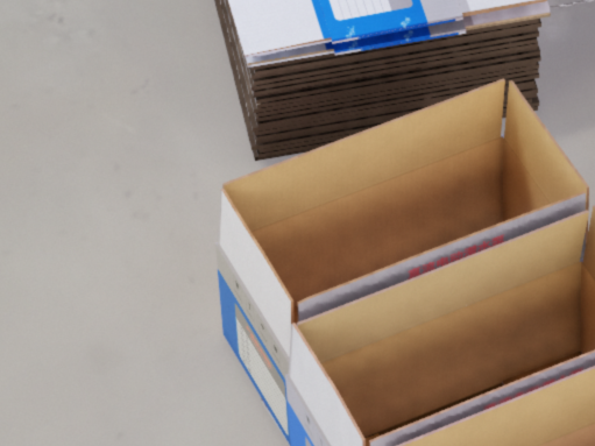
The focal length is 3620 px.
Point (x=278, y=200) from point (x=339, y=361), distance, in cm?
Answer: Roughly 23 cm
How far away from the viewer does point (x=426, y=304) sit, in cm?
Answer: Roughly 430 cm
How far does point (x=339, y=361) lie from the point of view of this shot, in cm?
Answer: Roughly 432 cm
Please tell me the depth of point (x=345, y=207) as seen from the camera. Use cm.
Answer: Roughly 450 cm
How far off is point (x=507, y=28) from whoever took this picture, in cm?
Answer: Roughly 469 cm
